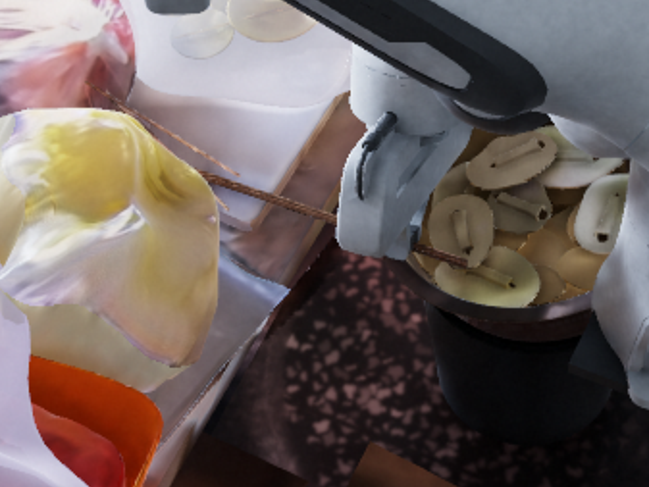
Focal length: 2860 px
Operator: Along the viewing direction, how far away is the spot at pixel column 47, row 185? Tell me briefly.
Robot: Looks like 2.00 meters.
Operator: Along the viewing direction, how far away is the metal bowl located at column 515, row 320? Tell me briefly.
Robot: Looks like 2.26 meters.
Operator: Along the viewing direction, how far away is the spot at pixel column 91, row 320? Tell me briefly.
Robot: Looks like 2.00 meters.
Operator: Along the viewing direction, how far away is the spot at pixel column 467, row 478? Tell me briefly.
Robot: Looks like 2.54 meters.
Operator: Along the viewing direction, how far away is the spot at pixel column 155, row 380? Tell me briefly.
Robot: Looks like 2.06 meters.
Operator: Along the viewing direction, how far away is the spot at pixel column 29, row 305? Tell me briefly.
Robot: Looks like 1.98 meters.
